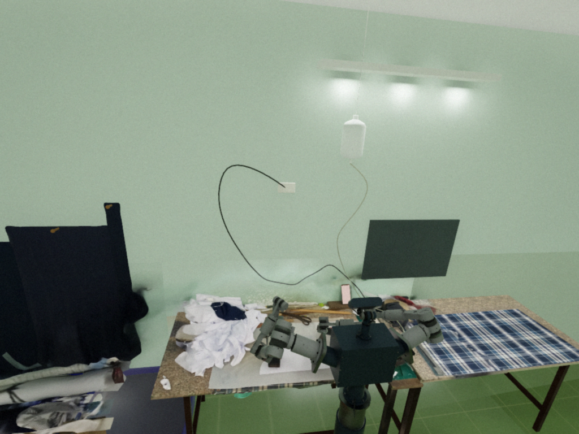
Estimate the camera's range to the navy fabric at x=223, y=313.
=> roughly 2.14 metres
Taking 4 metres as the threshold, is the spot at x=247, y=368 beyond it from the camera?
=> no
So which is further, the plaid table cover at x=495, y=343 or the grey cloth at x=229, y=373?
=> the plaid table cover
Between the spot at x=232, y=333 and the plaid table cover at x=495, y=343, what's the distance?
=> roughly 1.85 metres
